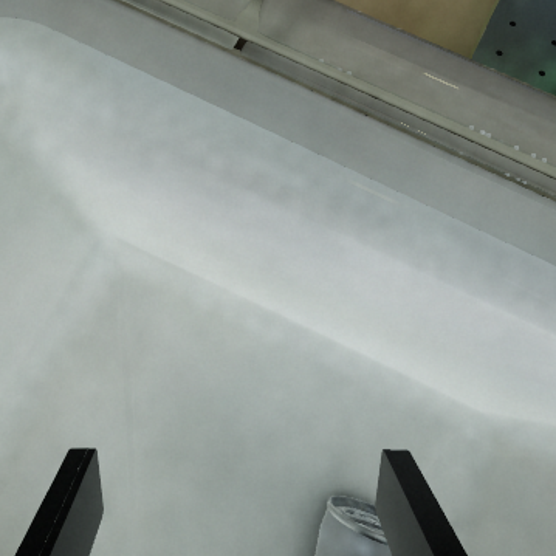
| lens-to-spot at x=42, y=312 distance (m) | 0.235 |
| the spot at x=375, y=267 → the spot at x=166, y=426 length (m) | 0.206 |
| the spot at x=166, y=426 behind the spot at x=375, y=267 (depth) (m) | 0.137 |
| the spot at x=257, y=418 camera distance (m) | 0.287 |
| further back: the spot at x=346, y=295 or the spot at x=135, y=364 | spot at x=135, y=364 |
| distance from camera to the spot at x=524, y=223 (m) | 0.118 |
